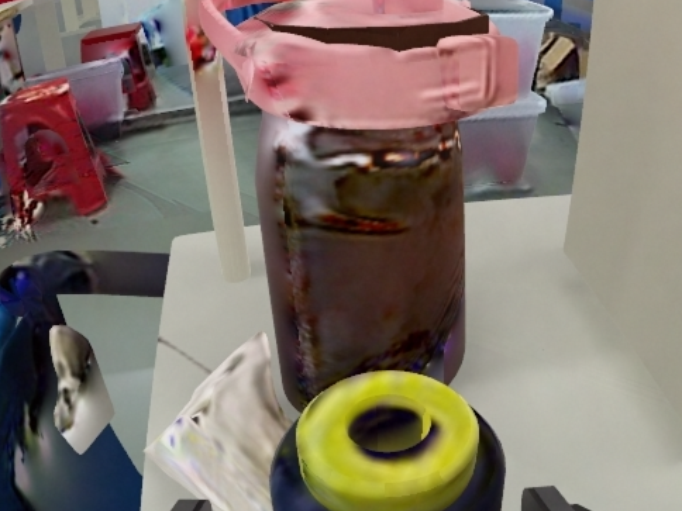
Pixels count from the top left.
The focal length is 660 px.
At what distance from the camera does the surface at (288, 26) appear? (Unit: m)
0.199m.
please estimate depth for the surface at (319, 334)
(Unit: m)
0.236m.
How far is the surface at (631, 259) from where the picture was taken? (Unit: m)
0.257m.
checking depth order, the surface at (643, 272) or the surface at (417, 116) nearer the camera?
The surface at (417, 116).
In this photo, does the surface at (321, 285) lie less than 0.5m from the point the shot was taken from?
Yes.
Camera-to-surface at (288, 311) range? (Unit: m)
0.241m.
